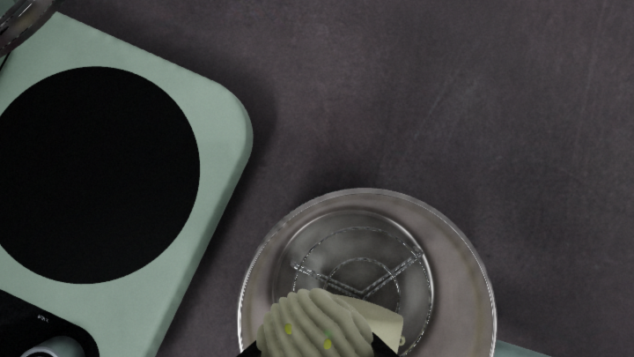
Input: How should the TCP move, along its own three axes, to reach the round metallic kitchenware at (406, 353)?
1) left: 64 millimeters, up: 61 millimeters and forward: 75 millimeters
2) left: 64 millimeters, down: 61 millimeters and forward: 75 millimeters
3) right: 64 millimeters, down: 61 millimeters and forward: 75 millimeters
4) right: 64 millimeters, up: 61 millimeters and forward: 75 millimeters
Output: 3) right: 64 millimeters, down: 61 millimeters and forward: 75 millimeters
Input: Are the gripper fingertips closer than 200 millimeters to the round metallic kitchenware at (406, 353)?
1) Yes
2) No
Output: 1) Yes
